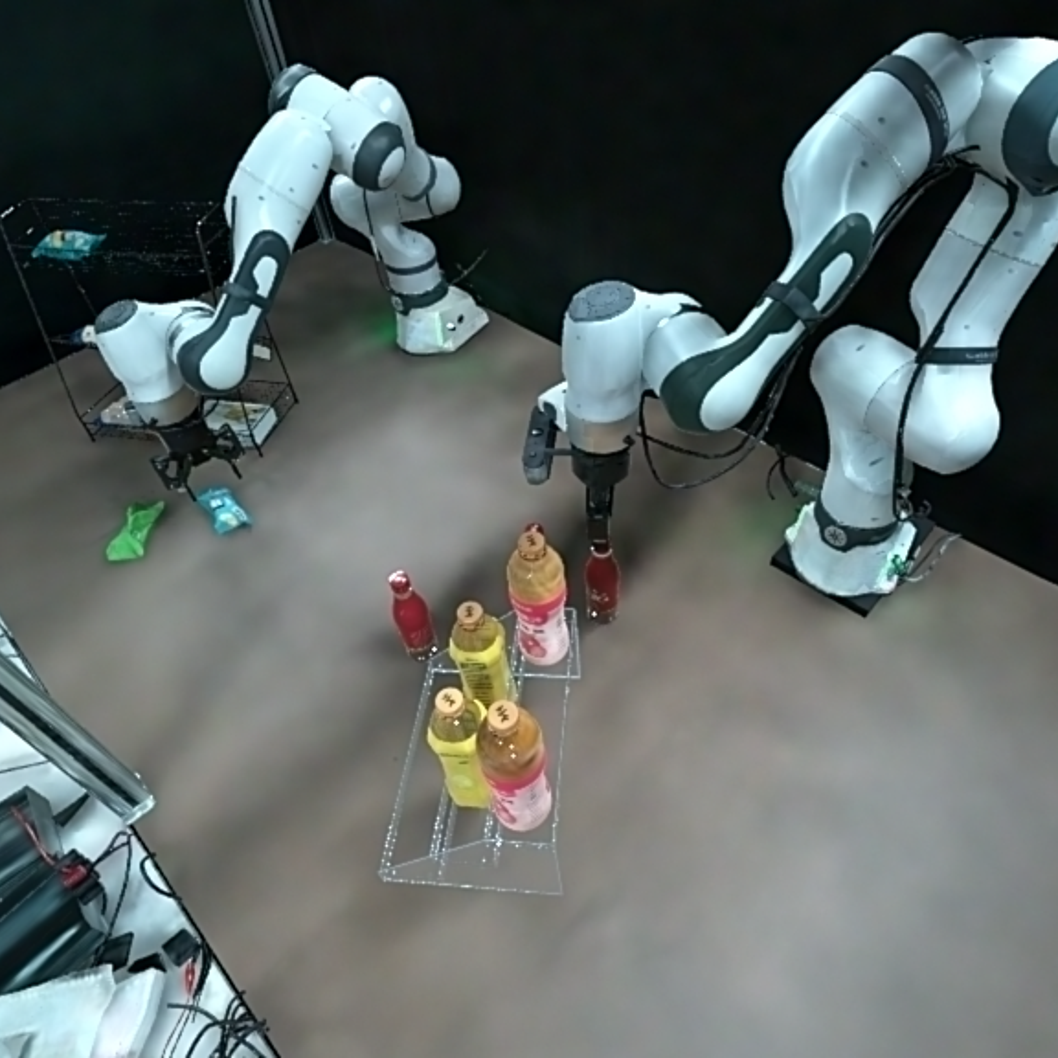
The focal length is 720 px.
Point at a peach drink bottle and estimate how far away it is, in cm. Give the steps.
Location: (504, 770)
Edges: (485, 777), (545, 764)
Span in pixels = √((545 − 485)² + (777 − 764)²) = 61 px
True span ≈ 5.9 cm
Distance = focal length × true span ÷ span in pixels = 720 × 5.9 ÷ 61 = 69.6 cm
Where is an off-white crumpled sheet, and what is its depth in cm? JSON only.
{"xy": [56, 1025], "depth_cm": 78.2}
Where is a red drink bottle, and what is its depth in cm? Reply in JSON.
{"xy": [414, 632], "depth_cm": 104.8}
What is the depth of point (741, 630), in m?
1.119
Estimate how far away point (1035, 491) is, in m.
1.083
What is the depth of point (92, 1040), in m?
0.774
